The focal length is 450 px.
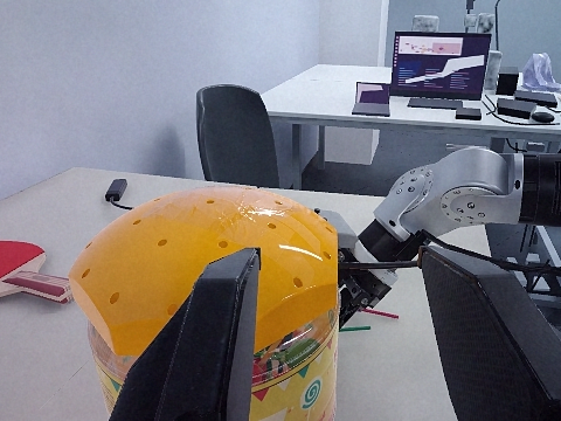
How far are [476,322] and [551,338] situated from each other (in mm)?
12

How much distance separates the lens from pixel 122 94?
3.794 ft

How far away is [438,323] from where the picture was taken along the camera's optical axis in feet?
0.30

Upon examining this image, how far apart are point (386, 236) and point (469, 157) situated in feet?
0.33

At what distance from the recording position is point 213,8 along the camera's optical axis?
1581 mm

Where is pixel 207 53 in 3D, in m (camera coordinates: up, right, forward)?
(0.541, -0.248, 1.573)

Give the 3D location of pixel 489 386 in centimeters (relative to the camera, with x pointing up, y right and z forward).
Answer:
(-2.7, 3.2, 6.7)

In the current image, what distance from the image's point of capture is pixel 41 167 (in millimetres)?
939

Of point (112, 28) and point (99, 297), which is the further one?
point (112, 28)

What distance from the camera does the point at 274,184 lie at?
154.1cm

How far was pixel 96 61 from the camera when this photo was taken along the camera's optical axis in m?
1.06

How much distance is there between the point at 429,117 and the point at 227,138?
29.90 inches

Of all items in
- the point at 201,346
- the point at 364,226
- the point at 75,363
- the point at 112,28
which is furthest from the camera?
the point at 112,28

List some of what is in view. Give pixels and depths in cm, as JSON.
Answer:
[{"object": "black usb adapter", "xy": [111, 197], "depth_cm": 81.6}]

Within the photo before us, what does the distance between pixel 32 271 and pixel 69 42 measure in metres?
0.59

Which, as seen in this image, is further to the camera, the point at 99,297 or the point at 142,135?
the point at 142,135

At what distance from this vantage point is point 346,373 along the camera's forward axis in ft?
1.41

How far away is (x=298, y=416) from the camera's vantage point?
24.3 centimetres
